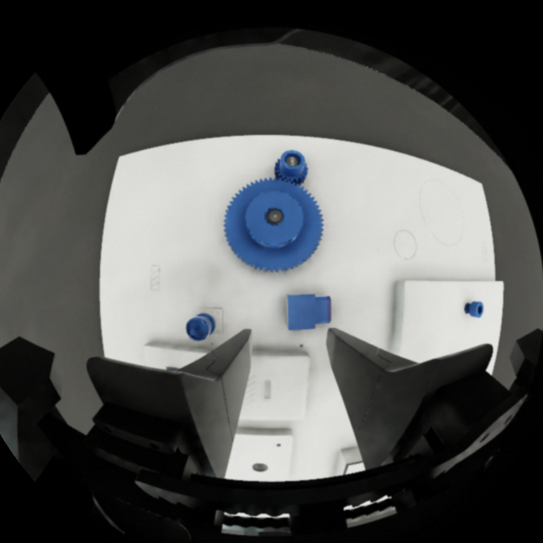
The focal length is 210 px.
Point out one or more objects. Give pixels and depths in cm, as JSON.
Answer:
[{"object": "small blue cylinder", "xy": [195, 331], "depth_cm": 10.1}, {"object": "large blue gear", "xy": [270, 245], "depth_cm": 12.1}]

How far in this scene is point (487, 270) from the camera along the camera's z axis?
0.456 feet

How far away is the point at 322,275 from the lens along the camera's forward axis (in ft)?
0.450

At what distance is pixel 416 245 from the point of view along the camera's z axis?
0.457 feet

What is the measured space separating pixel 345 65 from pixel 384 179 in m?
0.173

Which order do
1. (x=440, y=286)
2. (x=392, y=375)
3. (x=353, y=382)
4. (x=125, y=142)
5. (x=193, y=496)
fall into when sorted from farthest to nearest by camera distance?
(x=125, y=142)
(x=440, y=286)
(x=353, y=382)
(x=392, y=375)
(x=193, y=496)

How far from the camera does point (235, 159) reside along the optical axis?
0.464ft

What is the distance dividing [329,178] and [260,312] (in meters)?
0.107

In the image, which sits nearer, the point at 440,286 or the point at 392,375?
the point at 392,375

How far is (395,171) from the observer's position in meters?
0.143

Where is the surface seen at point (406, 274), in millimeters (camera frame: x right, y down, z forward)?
(101, 1, 138)

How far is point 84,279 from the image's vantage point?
142 mm

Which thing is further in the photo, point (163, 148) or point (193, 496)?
point (163, 148)

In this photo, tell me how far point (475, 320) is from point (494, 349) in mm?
62

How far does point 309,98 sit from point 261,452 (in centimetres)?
30.7

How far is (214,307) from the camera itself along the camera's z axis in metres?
0.135

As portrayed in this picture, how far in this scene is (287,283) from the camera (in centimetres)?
13.7

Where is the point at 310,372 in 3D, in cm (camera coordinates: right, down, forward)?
(2.7, 6.9, 13.4)
